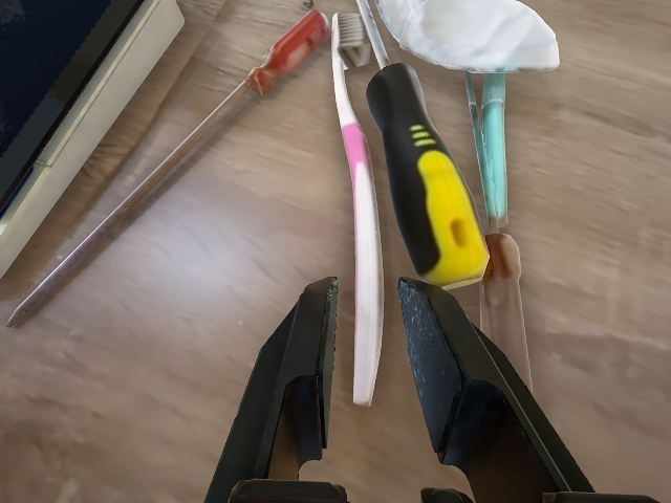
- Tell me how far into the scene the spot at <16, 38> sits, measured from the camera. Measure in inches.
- It's 4.8 inches away.
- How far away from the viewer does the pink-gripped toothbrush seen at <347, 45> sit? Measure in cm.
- It's 13.5 centimetres away.
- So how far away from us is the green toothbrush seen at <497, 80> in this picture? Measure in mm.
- Depth: 124 millimetres.
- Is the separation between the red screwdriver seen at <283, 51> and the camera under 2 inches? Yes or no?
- no
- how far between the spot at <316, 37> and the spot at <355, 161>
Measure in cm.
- Roughly 8.4 centimetres.
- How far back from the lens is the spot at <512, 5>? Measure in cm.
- Roughly 11.4 centimetres.
